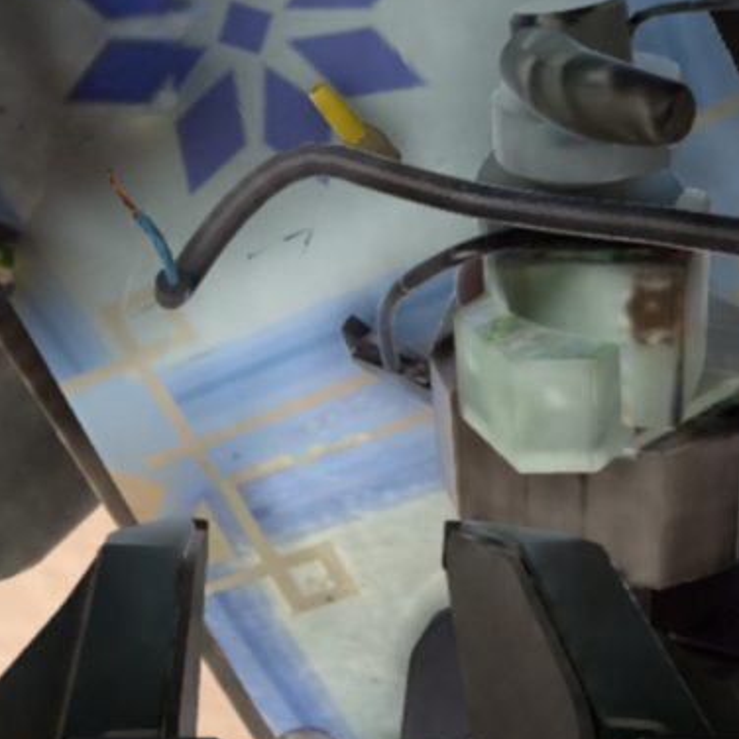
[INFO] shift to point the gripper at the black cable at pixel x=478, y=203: 4 centimetres to the right and 2 centimetres up.
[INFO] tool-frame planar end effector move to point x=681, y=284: 7 centimetres to the right and 0 centimetres up.
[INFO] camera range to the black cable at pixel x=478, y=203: 22 centimetres.
